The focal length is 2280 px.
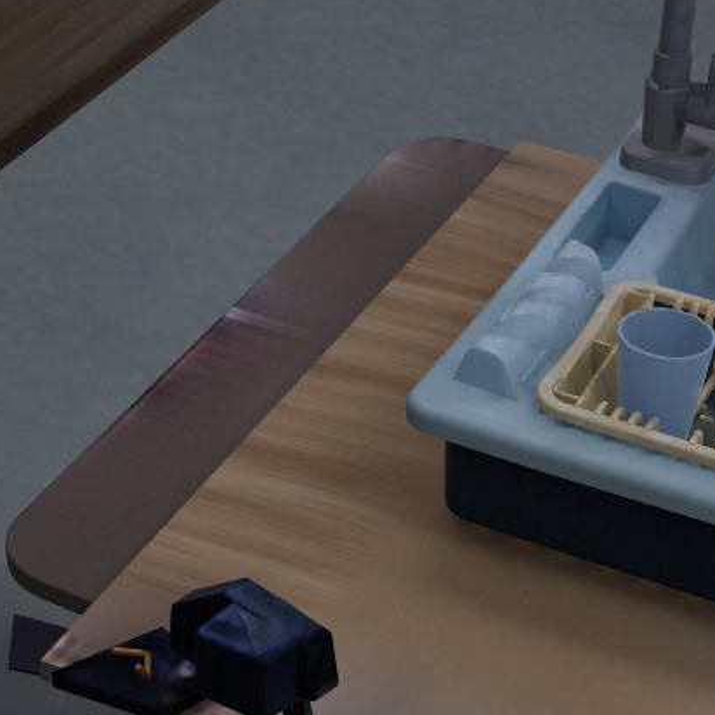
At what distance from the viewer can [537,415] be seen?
1111 mm

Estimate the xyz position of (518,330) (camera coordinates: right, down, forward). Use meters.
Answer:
(0.081, -0.014, 1.146)

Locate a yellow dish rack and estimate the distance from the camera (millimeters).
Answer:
(587,391), 1117 millimeters

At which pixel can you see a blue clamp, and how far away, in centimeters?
[207, 639], 98.7 centimeters

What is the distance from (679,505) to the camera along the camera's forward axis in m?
1.069

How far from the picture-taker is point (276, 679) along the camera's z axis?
0.986 m

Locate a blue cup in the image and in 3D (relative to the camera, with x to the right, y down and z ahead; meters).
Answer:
[655, 379], at (0.143, 0.010, 1.095)

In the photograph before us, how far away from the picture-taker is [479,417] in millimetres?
1108

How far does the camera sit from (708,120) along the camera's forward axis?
4.237 feet

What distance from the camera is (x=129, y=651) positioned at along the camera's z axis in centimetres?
105.5

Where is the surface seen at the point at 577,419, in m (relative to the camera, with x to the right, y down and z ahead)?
(0.106, 0.030, 1.101)

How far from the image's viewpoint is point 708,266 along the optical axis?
1.320m

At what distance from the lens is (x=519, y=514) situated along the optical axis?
3.769 feet

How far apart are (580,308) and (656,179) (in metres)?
0.160
